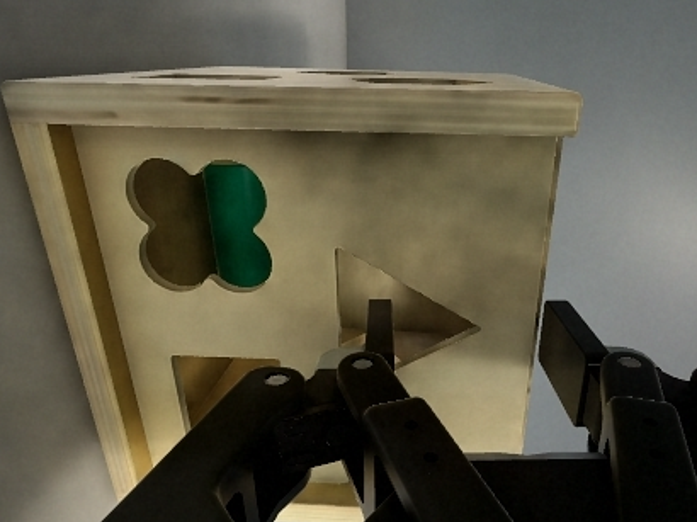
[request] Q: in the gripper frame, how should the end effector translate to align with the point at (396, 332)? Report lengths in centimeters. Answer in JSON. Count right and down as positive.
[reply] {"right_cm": -1.9, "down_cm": 5.8}
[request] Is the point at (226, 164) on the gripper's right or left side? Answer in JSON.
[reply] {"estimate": "left"}
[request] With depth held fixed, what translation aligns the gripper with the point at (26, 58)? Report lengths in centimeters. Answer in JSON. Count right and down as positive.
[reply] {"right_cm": -11.7, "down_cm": -7.7}
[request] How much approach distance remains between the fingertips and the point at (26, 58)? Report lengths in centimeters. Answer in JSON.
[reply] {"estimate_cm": 0.6}
